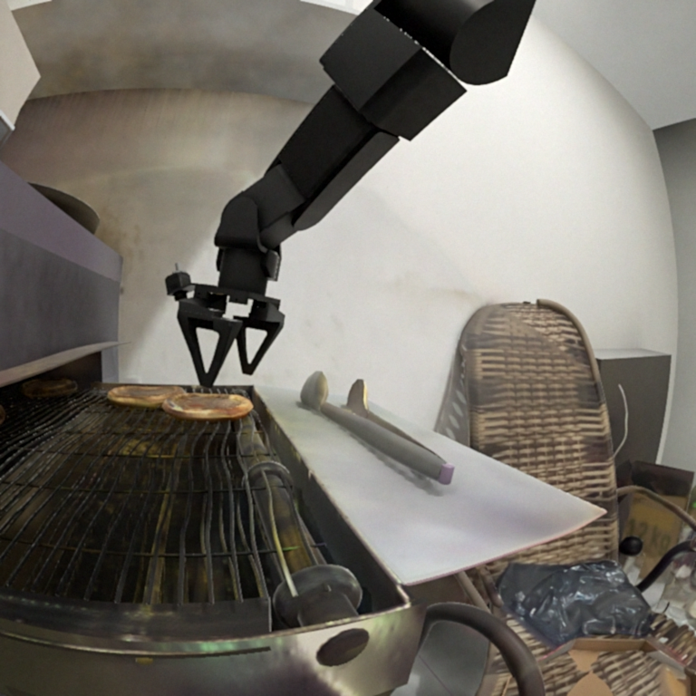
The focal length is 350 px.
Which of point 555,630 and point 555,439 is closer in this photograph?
point 555,630

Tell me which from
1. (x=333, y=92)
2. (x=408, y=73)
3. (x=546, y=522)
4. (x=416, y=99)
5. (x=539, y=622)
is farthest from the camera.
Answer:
(x=539, y=622)

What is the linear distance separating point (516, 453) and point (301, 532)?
0.70 meters

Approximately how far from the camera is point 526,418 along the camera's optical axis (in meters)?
0.74

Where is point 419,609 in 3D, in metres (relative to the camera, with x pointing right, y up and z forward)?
(0.027, -0.100, 0.106)

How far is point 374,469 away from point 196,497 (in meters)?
0.17

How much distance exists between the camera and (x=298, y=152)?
1.002 feet

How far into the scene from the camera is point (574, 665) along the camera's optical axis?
0.35 meters

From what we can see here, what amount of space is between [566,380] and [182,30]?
1.14m

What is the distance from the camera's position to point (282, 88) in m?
0.60

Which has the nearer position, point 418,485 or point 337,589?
point 337,589

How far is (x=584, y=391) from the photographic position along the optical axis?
2.478ft

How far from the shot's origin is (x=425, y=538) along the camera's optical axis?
160 mm

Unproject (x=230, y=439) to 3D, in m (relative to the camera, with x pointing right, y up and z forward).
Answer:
(-0.161, -0.125, 0.448)

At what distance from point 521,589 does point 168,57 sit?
4.371 ft

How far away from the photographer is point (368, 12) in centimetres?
20.0

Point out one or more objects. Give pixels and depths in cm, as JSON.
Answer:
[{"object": "baked pastry", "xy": [53, 388], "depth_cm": 36.3}, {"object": "black plastic bag", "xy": [596, 606], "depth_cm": 45.5}, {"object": "round meat pastry", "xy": [224, 410], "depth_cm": 34.8}, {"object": "brown cardboard lid", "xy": [579, 653], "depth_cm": 37.7}]

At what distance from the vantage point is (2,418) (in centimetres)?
22.7
